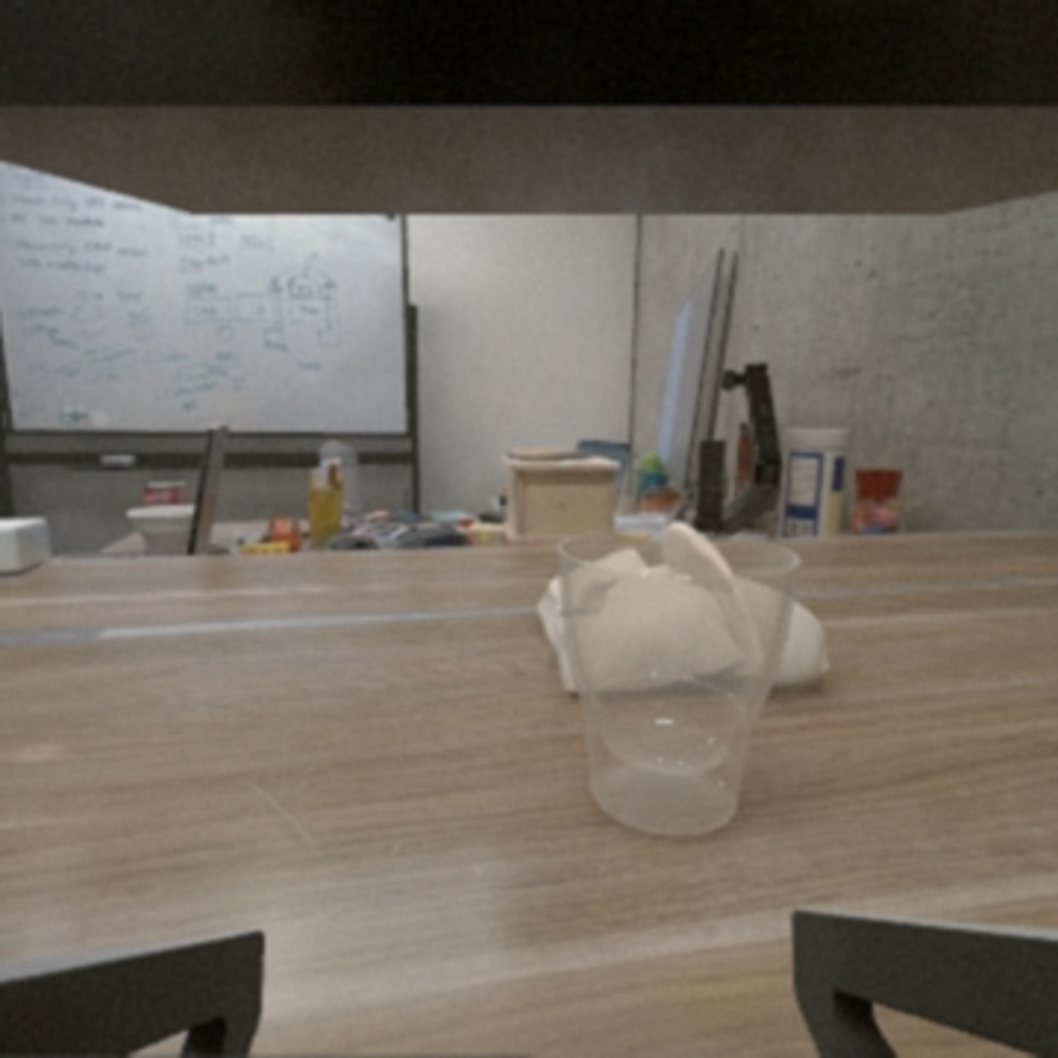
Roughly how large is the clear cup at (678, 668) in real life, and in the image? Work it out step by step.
Actual size ≈ 12.7 cm
Opposite edges: (678, 532), (678, 833)
Size in the image = 833 - 532 = 301 px
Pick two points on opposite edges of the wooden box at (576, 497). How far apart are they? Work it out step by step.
Actual size ≈ 14.3 cm
Opposite edges: (508, 496), (613, 499)
Size in the image = sqrt((613 - 508)^2 + (499 - 496)^2) = 105 px
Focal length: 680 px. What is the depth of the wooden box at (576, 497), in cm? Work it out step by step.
Distance from the camera = focal length * actual size / size in the image = 680 * 14.3 / 105 = 92.6 cm
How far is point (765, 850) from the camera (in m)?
0.252
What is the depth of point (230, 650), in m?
0.455
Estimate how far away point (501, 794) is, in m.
0.287
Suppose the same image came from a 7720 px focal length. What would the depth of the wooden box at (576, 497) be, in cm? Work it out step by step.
Distance from the camera = focal length * actual size / size in the image = 7720 * 14.3 / 105 = 1051.4 cm
